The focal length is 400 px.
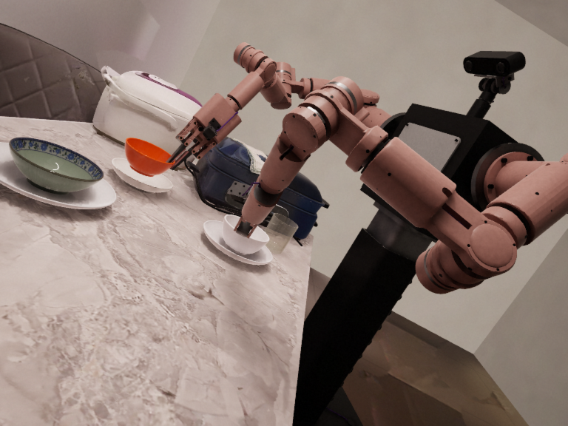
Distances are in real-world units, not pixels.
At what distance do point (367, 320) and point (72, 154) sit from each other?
0.807 m

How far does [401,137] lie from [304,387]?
73.6cm

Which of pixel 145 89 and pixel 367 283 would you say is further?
pixel 145 89

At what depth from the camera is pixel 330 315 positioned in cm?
107.6

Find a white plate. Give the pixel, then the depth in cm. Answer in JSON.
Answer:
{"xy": [260, 256], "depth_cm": 92.7}

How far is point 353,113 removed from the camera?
0.504 metres

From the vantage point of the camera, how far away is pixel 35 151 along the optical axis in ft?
2.390

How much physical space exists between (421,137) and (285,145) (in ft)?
2.003

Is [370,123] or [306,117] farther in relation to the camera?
[370,123]

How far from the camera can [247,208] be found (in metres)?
0.619

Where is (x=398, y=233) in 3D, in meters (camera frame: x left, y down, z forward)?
(-0.287, 0.051, 0.995)

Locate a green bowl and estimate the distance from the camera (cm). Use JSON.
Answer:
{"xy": [62, 170], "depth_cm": 75.6}

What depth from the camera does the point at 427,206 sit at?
1.460 feet

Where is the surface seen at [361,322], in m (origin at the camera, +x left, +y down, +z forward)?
(-0.207, 0.294, 1.059)

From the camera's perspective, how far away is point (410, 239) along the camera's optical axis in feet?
3.315

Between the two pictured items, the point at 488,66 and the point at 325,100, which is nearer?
the point at 325,100

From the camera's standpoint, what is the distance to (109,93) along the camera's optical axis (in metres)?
1.154

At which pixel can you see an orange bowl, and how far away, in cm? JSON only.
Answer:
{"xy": [147, 154], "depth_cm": 93.8}

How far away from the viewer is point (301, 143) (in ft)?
1.577

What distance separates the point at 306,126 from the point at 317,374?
832mm
